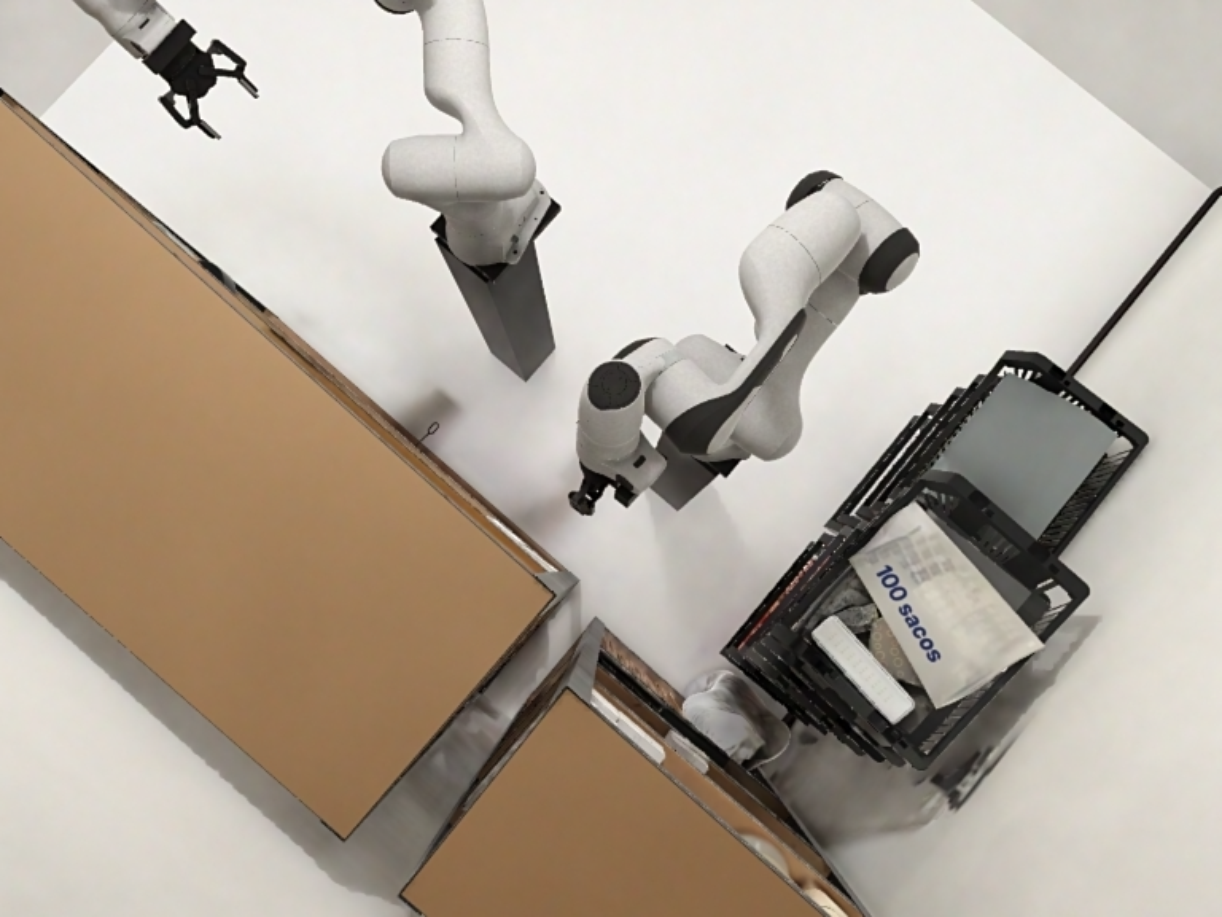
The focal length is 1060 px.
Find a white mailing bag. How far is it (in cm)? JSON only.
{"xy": [910, 554], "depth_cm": 182.2}
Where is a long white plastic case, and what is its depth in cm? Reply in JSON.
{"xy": [861, 672], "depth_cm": 176.5}
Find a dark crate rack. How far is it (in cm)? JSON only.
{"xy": [772, 658], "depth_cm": 214.8}
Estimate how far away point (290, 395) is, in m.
1.317
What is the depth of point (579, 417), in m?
1.416
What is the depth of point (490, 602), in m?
1.290
